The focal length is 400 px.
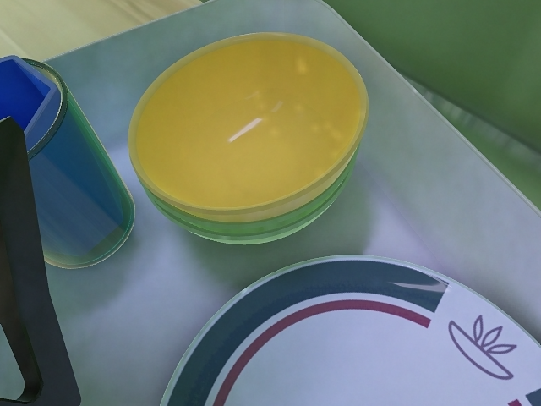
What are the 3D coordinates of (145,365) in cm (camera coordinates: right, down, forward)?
(-6.6, 8.6, 21.1)

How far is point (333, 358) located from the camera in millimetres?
195

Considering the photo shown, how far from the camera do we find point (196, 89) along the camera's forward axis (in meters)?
0.234

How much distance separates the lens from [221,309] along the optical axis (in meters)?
0.196

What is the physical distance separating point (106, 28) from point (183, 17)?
162 millimetres

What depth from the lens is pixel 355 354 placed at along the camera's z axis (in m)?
0.195

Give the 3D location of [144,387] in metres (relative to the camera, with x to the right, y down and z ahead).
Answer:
(-0.065, 0.095, 0.206)

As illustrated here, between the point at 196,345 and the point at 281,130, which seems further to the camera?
the point at 281,130

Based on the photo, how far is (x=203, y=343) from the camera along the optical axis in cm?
19.0

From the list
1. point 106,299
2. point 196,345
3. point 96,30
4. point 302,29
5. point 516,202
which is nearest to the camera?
point 516,202

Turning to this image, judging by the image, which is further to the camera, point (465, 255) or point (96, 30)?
point (96, 30)

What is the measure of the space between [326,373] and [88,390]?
0.124m

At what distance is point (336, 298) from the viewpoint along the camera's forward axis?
20.5 centimetres

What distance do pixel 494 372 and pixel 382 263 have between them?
0.225ft

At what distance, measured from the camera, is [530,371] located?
6.99 inches

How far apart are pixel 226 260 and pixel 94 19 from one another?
285 mm

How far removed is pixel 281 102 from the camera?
241 mm

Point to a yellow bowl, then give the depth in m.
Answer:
(202, 117), 0.239 m
